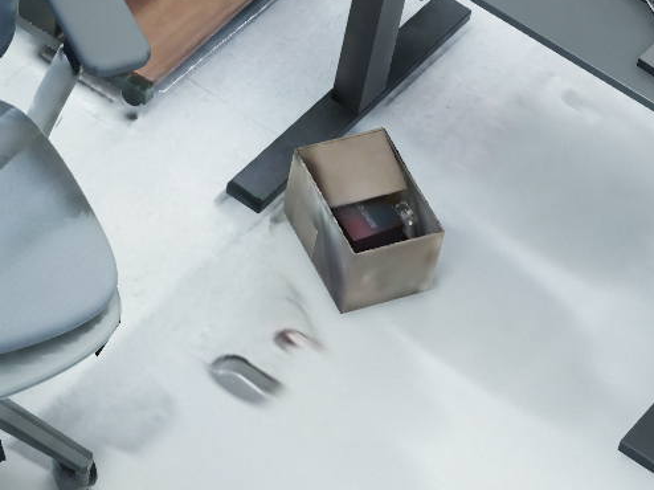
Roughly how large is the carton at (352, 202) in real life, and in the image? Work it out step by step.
Physical size ≈ 27.9 cm
Edges: (320, 143), (405, 296)
Apparent size = √((405 − 320)² + (296 − 143)²) = 175 px
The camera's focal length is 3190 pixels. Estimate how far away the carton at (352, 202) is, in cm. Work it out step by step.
Distance from the camera = focal length × physical size / apparent size = 3190 × 27.9 / 175 = 508.6 cm
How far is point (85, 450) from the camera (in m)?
4.657
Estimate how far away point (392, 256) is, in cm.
498.8
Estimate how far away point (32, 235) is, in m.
4.305
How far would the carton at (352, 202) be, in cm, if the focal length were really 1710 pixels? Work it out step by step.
Distance from the camera = focal length × physical size / apparent size = 1710 × 27.9 / 175 = 272.6 cm
